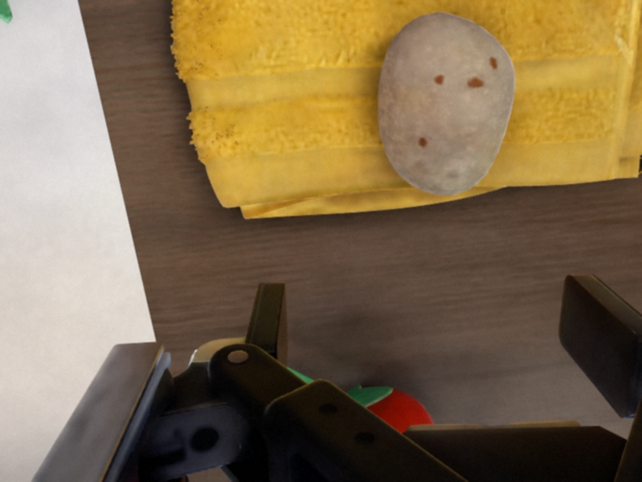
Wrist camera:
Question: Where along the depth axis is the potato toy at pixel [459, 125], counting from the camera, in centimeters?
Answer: About 16.5 cm

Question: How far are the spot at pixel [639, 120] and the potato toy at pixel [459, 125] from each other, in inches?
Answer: About 3.5 in

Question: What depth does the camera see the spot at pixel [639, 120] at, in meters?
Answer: About 0.210 m

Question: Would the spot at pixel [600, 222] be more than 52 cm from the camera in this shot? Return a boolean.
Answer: False

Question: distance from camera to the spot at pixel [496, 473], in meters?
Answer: About 0.087 m

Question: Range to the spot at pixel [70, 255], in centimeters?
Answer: About 101.3 cm

